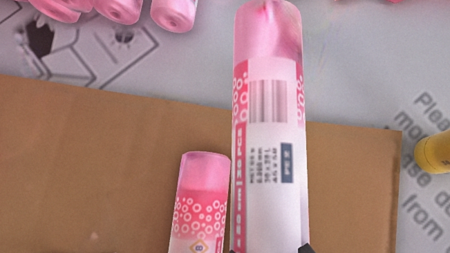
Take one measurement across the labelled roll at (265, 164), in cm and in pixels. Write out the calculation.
Physical span ≈ 2.8 cm
Opposite edges: (231, 164), (306, 164)
Apparent span = 306 - 231 = 75 px
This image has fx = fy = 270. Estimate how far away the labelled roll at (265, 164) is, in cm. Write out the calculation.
Depth = focal length * physical span / apparent span = 270 * 2.8 / 75 = 10.1 cm
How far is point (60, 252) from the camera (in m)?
0.166
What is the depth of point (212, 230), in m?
0.149
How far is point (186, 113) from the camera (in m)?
0.182
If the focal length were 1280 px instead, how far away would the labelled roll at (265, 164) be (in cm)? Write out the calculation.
Depth = focal length * physical span / apparent span = 1280 * 2.8 / 75 = 47.8 cm
